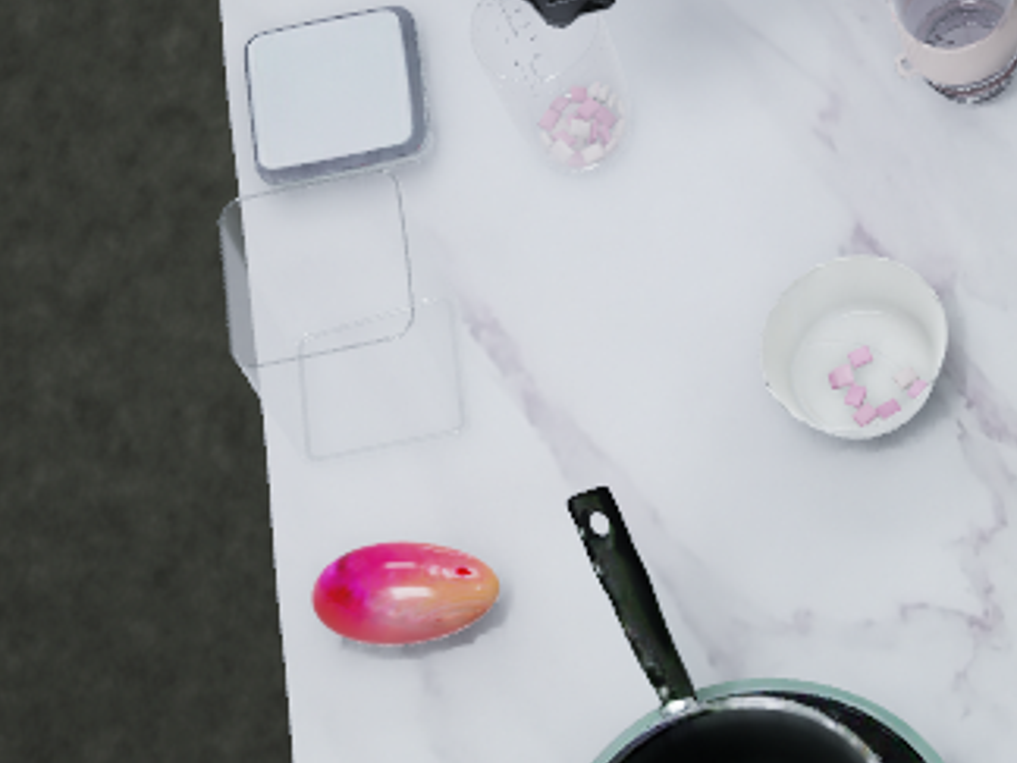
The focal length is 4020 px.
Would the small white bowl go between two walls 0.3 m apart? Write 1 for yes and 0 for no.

1

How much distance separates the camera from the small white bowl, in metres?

Approximately 2.61 m

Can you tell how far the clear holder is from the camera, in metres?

Approximately 2.51 m

